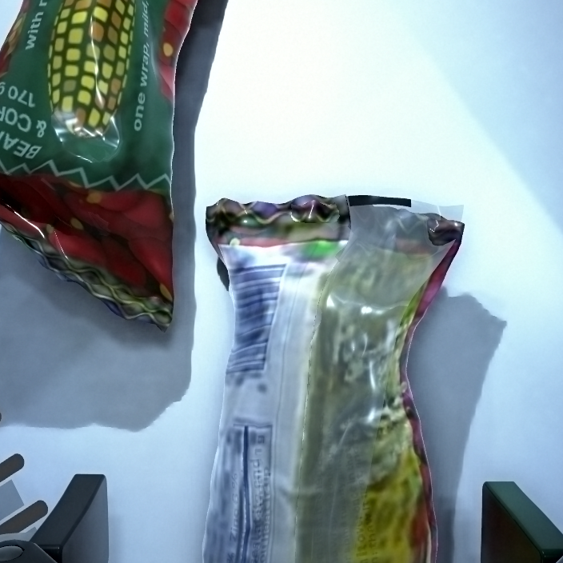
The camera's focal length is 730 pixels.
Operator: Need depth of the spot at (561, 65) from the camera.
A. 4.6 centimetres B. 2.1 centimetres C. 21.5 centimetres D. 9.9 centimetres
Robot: C
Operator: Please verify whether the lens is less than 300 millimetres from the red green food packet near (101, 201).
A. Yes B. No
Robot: A
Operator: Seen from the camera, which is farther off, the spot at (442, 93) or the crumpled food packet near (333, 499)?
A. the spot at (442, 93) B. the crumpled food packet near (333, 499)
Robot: A
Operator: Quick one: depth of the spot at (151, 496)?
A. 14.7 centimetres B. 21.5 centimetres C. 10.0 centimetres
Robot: B
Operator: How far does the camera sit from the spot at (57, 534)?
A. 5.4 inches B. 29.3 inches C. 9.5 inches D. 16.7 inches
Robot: A
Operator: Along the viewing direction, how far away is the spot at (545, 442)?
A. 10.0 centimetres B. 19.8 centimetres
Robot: B
